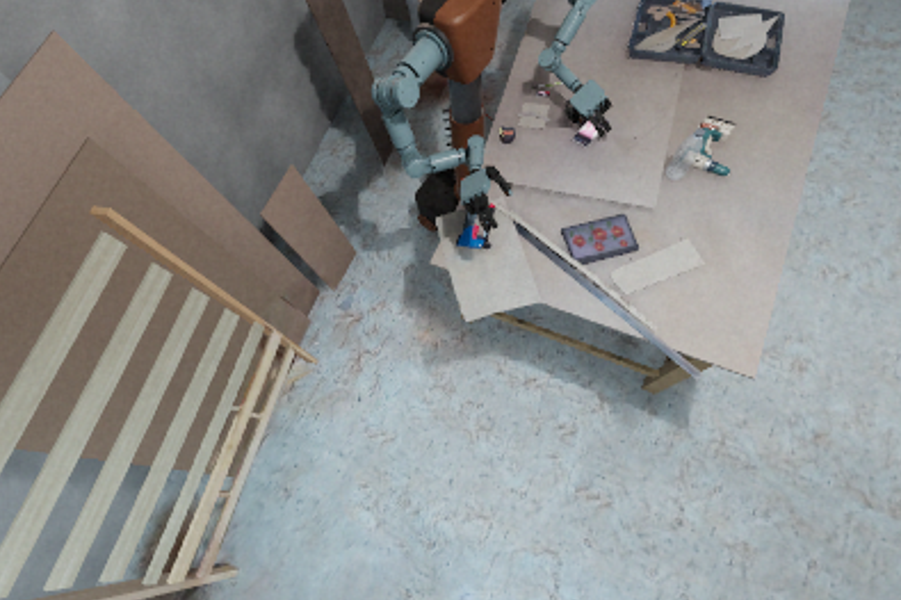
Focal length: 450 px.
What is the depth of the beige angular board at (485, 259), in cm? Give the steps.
Real size ≈ 30.2 cm
Edges: (449, 272), (522, 248)
Size in pixels = √((522 − 449)² + (272 − 248)²) = 77 px
Distance from the camera = focal length × real size ÷ size in pixels = 450 × 30.2 ÷ 77 = 176.5 cm
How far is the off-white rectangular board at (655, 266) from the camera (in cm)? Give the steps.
Real size ≈ 31.9 cm
Edges: (615, 285), (695, 249)
Size in pixels = √((695 − 615)² + (285 − 249)²) = 88 px
Distance from the camera = focal length × real size ÷ size in pixels = 450 × 31.9 ÷ 88 = 163.1 cm
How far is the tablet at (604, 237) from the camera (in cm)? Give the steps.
Real size ≈ 24.3 cm
Edges: (568, 247), (631, 231)
Size in pixels = √((631 − 568)² + (247 − 231)²) = 65 px
Distance from the camera = focal length × real size ÷ size in pixels = 450 × 24.3 ÷ 65 = 168.2 cm
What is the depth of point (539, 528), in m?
2.161
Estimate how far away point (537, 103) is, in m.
1.974
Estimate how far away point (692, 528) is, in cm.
205.5
